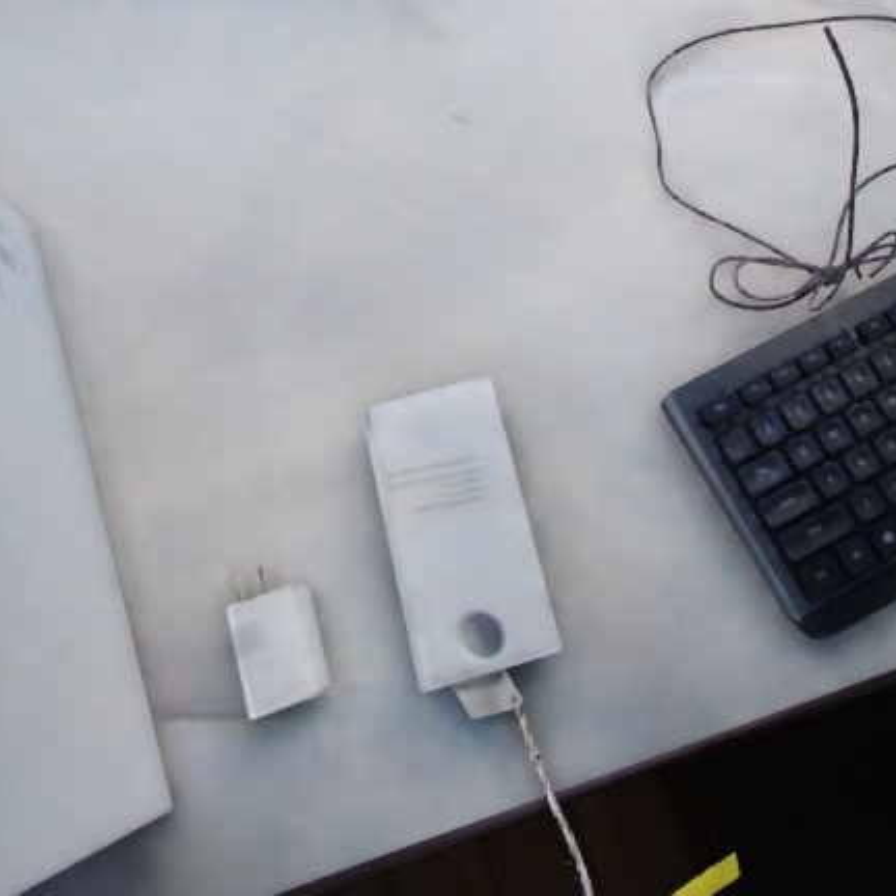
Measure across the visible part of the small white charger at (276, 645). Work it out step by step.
Actual size ~ 7.0 cm
Edge pixels: (259, 566), (290, 704)
Size in pixels = sqrt((290 - 259)**2 + (704 - 566)**2) = 141 px
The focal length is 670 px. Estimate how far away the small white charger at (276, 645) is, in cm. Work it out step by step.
Distance = focal length * actual size / size in pixels = 670 * 7.0 / 141 = 33.3 cm
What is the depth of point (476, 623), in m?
0.324
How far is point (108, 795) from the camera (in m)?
0.293
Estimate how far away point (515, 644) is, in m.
0.322
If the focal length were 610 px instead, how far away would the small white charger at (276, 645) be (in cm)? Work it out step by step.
Distance = focal length * actual size / size in pixels = 610 * 7.0 / 141 = 30.3 cm
